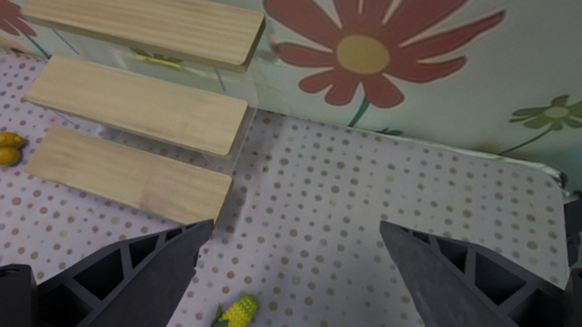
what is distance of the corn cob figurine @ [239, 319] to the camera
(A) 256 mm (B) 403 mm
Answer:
A
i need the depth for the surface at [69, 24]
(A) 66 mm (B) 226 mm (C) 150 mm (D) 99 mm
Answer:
B
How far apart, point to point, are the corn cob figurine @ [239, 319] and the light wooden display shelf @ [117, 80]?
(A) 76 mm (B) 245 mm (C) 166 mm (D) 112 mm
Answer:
B
